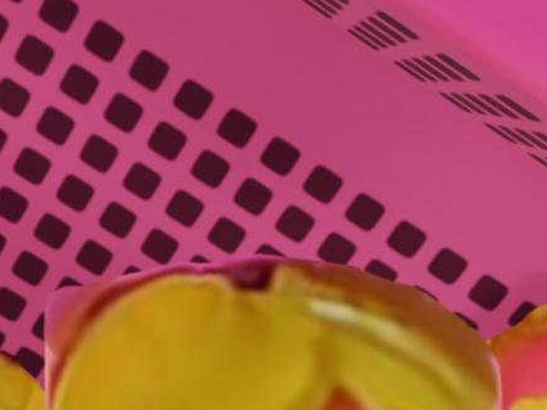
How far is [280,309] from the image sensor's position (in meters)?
0.113

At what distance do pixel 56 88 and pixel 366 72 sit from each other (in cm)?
7.8

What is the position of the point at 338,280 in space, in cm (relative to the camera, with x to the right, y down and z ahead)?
(0.8, 0.9, 11.6)

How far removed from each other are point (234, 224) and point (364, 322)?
0.453 feet

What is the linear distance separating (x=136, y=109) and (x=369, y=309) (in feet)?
0.463

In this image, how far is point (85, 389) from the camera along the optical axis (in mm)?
113

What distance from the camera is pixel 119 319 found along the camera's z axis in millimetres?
115

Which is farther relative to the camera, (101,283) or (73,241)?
(73,241)

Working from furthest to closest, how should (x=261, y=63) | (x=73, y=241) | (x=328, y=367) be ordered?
(x=73, y=241) > (x=261, y=63) > (x=328, y=367)

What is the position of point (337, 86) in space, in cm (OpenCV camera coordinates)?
(1.6, -2.9, 23.4)

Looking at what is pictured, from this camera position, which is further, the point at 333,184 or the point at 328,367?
the point at 333,184

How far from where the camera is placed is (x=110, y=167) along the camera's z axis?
248 millimetres

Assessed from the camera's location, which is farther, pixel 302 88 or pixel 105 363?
pixel 302 88

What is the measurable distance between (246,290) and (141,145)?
13.6 cm

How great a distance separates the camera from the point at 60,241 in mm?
256

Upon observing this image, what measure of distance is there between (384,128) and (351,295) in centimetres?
12.6

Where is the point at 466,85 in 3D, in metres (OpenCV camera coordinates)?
(0.037, -0.023, 0.181)

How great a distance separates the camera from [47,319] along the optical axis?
0.393ft

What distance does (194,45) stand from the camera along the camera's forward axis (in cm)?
23.5

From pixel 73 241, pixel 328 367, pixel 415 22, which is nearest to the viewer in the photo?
pixel 328 367

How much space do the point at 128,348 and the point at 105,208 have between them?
0.467 feet

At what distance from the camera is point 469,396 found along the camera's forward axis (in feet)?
0.370

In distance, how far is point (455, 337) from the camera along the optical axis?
0.378 ft
